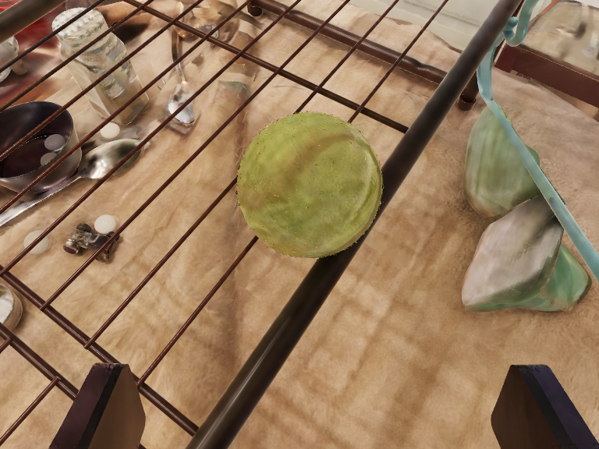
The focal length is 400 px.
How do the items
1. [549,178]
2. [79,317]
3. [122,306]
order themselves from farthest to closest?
[549,178] → [79,317] → [122,306]

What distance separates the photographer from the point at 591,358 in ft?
0.998

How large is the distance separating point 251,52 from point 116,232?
0.334 metres

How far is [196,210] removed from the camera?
345mm

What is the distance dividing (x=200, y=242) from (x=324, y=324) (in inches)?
4.80

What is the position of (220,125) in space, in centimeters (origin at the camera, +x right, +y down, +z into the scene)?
(-7.8, -9.8, 39.3)

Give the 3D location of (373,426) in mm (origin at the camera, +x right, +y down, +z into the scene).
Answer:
(52, 143, 283)

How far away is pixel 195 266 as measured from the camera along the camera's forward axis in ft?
1.036

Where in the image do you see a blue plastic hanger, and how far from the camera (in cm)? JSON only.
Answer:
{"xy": [565, 216], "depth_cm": 21.4}

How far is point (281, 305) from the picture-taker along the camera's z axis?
325mm

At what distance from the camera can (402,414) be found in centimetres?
28.6

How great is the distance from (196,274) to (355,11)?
402 mm

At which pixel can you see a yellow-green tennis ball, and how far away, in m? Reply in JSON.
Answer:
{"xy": [312, 177], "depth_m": 0.147}

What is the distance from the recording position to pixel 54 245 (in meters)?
0.351

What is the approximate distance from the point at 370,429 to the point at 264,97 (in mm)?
334

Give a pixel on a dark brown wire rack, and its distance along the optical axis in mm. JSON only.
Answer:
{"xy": [265, 356], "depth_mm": 166}

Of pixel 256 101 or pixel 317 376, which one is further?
pixel 256 101

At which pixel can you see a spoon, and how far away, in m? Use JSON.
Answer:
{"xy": [108, 159], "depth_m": 0.382}

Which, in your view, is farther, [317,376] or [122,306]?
[317,376]

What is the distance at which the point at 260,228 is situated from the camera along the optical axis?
162 millimetres

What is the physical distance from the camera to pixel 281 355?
0.552 ft
